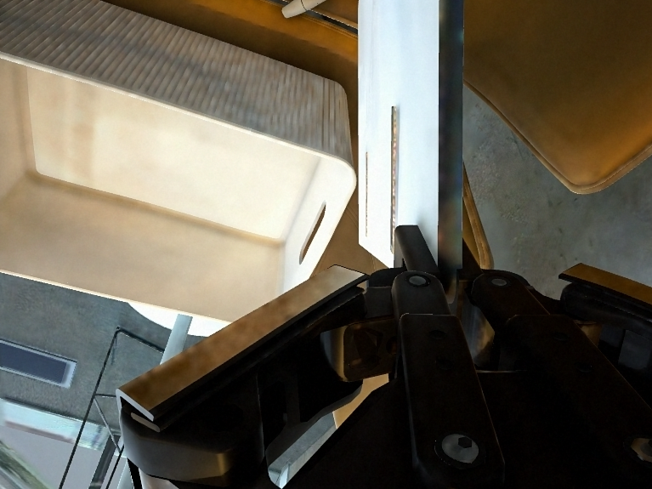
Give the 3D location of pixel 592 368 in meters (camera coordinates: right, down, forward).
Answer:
(0.044, 0.020, 0.084)

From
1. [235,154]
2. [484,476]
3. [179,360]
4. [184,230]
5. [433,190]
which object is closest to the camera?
[484,476]

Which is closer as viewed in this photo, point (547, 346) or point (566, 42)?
point (547, 346)

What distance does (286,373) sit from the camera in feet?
0.332

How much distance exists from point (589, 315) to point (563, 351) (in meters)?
0.028

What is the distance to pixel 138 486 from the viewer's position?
8.9 centimetres

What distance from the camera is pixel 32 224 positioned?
63.9cm

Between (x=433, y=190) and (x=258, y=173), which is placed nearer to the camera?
(x=433, y=190)

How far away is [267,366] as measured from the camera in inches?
3.76

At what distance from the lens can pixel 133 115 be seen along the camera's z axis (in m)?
0.609

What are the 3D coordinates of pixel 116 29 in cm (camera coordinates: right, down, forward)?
(-19.6, -20.2, 48.1)

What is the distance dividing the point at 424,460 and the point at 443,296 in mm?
52

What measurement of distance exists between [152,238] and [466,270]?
0.611m

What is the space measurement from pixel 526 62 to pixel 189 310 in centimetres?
45.9

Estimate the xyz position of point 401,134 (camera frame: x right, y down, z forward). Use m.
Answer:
(0.028, -0.041, 0.193)

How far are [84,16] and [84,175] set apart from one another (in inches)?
9.89

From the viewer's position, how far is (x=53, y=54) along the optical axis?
41.9cm

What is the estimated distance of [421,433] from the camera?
7.2 cm

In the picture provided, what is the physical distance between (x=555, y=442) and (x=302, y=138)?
1.326 ft

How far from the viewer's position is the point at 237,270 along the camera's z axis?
2.281ft

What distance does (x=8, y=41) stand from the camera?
415 millimetres

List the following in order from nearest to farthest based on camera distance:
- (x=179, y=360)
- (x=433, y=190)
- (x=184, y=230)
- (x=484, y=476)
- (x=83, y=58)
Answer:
(x=484, y=476) < (x=179, y=360) < (x=433, y=190) < (x=83, y=58) < (x=184, y=230)

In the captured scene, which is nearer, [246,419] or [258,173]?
[246,419]
